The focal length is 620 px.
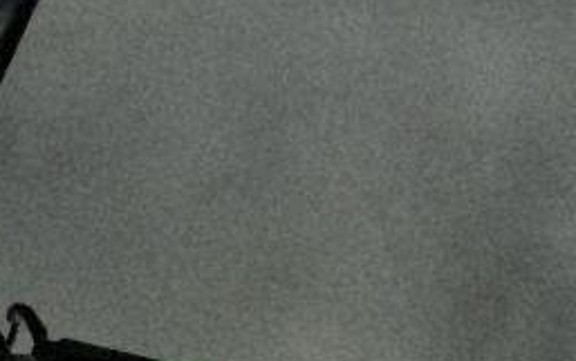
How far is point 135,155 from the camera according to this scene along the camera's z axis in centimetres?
49.2

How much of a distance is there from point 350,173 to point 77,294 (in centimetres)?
22.0

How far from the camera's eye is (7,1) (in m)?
0.582

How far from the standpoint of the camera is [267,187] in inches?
18.68

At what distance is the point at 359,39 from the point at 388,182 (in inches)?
5.51

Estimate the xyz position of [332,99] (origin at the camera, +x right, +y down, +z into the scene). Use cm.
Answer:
(3.6, -6.2, 51.4)

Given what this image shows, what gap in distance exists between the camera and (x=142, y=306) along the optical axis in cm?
42.8

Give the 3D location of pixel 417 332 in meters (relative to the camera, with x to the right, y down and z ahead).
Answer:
(0.089, 0.105, 0.413)

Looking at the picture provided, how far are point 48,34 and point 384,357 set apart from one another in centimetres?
39.4

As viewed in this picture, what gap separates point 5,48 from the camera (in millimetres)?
564

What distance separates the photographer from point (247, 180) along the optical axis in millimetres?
478

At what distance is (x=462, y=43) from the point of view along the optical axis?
540mm

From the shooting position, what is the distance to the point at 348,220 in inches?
18.04

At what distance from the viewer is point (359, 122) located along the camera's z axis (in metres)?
0.502

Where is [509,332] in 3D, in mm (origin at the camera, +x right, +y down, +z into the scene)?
(151, 105, 411)
